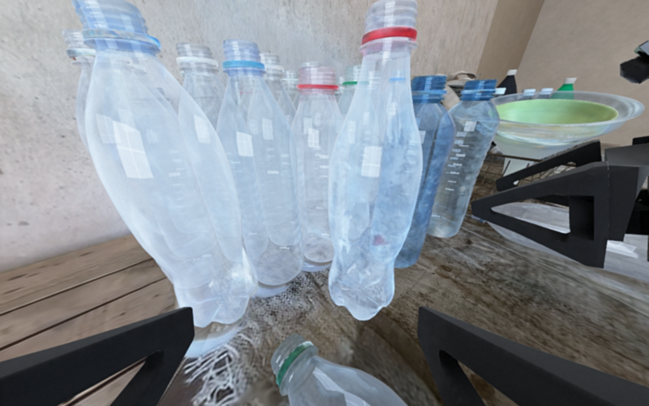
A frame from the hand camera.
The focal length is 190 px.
Prompt: depth from camera for the standing bottle near (251, 113)
(A) 28.0 centimeters
(B) 13.5 centimeters
Response: (B) 13.5 centimeters

Prompt: Please estimate how far the clear bottle near (369, 238) lies from the standing bottle near (251, 113).
(A) 2.6 centimeters
(B) 5.6 centimeters
(C) 1.2 centimeters
(D) 12.0 centimeters
Response: (D) 12.0 centimeters

Prompt: What's the distance to the clear bottle near (369, 238) from the camera position?
(A) 6.8 centimeters
(B) 12.7 centimeters
Response: (B) 12.7 centimeters

Prompt: Pixel (514, 242) is how far from the camera?
(A) 18.3 centimeters
(B) 27.7 centimeters
(C) 41.8 centimeters
Response: (B) 27.7 centimeters

Prompt: Distance of pixel (633, 140) from camera < 10 centimeters?
(A) Yes
(B) No
Response: (B) No

Prompt: How far does pixel (563, 240) lie from the point of view of this shot?
(A) 20.1 centimeters
(B) 13.6 centimeters
(C) 6.2 centimeters
(D) 9.2 centimeters
Response: (B) 13.6 centimeters

Prompt: How far is pixel (469, 286) from where the picture was taken?
(A) 21.2 centimeters
(B) 45.7 centimeters
Response: (A) 21.2 centimeters

Prompt: Please report the distance between the lens and pixel (556, 122).
(A) 69.4 centimeters
(B) 122.5 centimeters
(C) 216.4 centimeters
(D) 39.3 centimeters
Response: (D) 39.3 centimeters

